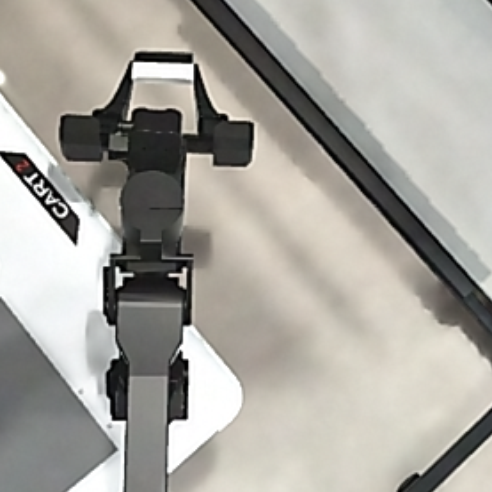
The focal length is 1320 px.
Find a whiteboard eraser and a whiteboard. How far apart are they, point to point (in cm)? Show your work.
Whiteboard eraser: at (171, 63), depth ≈ 129.3 cm
Whiteboard: at (382, 7), depth ≈ 131.0 cm
Difference across the image ≈ 21.4 cm
Depth difference = 131.0 − 129.3 = 1.7 cm
Total distance = √(difference across the image² + depth difference²) = √(21.4² + 1.7²) = 21.5 cm
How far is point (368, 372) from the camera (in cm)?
230.0
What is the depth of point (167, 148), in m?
1.230
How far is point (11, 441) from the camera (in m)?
1.499
